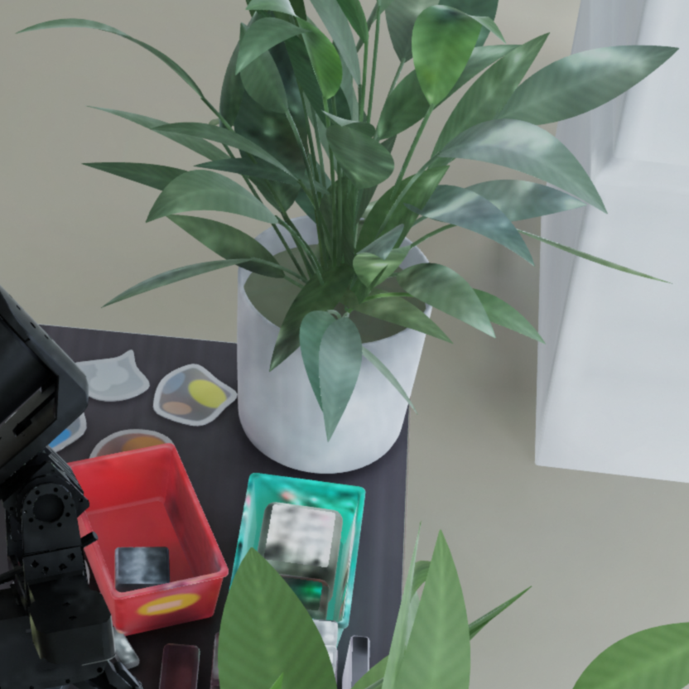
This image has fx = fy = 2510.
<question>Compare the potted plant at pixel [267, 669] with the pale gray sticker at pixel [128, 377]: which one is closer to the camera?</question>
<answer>the potted plant</answer>
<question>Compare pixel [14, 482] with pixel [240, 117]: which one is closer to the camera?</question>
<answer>pixel [14, 482]</answer>
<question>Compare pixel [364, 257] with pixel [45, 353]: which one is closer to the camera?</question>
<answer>pixel [45, 353]</answer>
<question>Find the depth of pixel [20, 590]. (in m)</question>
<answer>1.67 meters</answer>
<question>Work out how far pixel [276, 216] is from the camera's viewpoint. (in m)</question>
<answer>1.87 meters</answer>
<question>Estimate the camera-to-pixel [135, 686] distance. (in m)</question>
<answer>1.71 meters</answer>
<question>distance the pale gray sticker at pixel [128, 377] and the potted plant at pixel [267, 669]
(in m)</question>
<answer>0.77 meters</answer>
